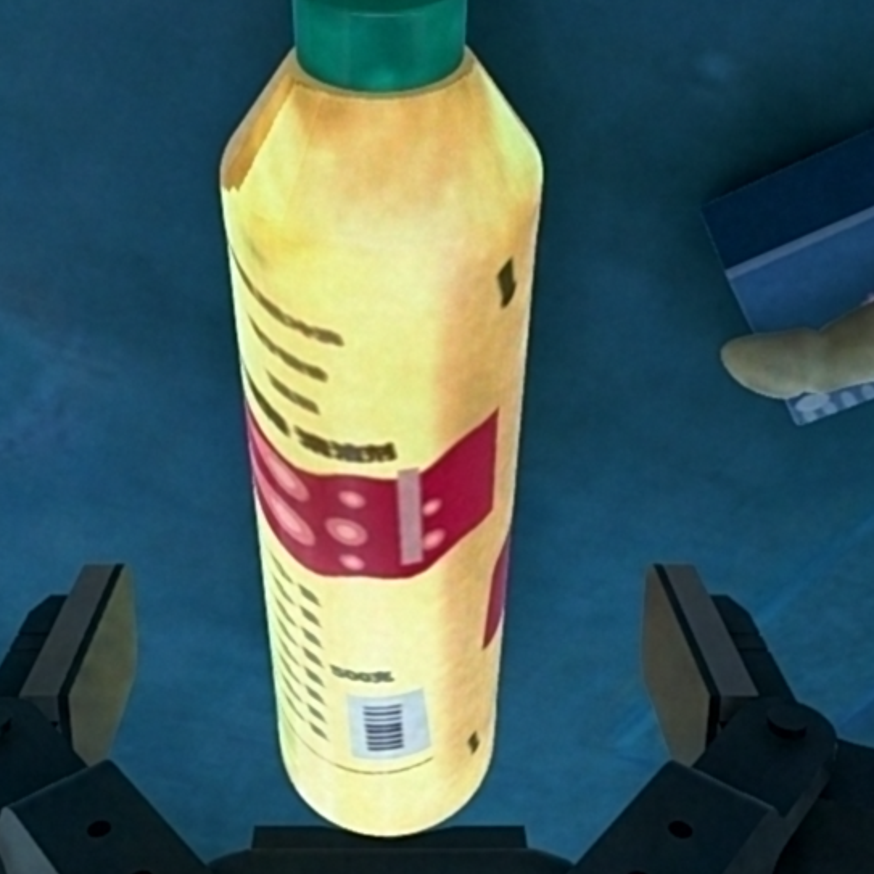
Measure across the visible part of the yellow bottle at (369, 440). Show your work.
Physical span ≈ 5.4 cm
Edges: (249, 443), (518, 438)
Span in pixels = √((518 − 249)² + (443 − 438)²) = 269 px
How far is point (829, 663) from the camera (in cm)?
34.3
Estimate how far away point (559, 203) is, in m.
0.247
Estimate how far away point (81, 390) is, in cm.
27.9
